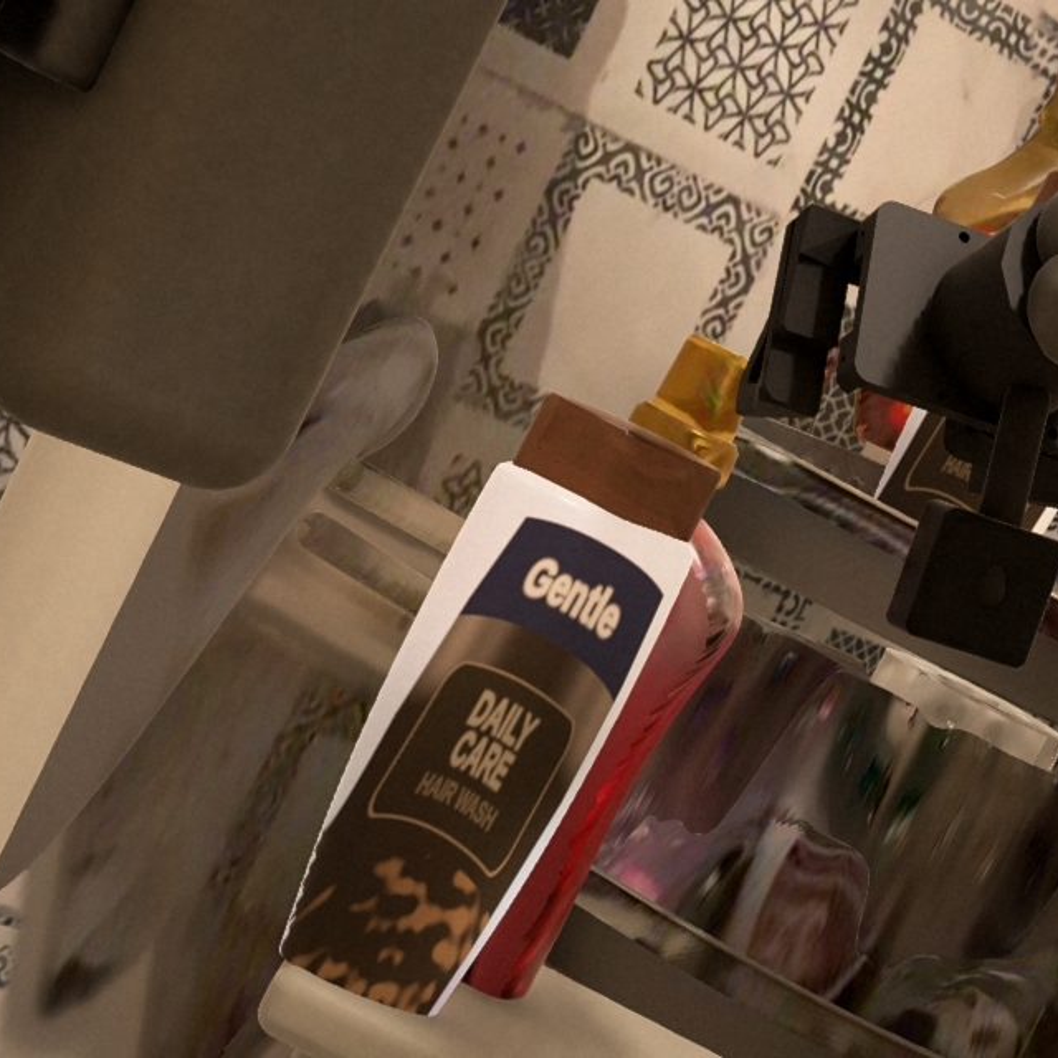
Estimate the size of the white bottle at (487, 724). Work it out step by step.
Real span ≈ 21.9 cm
Opposite edges: (353, 993), (637, 425)
Apparent span = √((637 - 353)² + (993 - 425)²) = 635 px
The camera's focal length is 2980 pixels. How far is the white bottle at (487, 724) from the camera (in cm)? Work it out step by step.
Distance from the camera = focal length · real span / apparent span = 2980 · 21.9 / 635 = 102.8 cm
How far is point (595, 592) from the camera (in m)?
1.011
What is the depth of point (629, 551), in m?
1.011
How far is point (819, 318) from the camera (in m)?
0.962
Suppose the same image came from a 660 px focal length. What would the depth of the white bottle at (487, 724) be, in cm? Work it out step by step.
Distance from the camera = focal length · real span / apparent span = 660 · 21.9 / 635 = 22.8 cm
